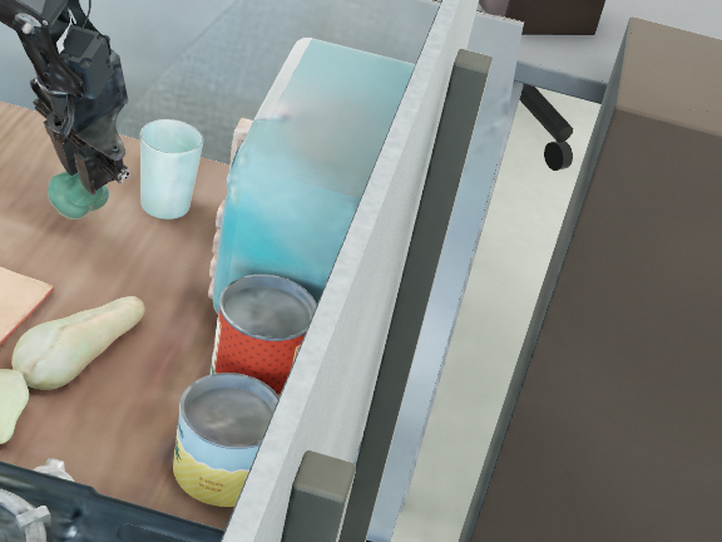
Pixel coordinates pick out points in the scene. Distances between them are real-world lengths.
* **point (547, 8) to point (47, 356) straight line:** 70.9 centimeters
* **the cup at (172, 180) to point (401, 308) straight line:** 24.1 centimeters
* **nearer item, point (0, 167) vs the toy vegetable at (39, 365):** the toy vegetable at (39, 365)
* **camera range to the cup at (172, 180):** 106.5 centimeters
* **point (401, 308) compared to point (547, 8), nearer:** point (401, 308)
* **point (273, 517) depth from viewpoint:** 48.8 centimeters
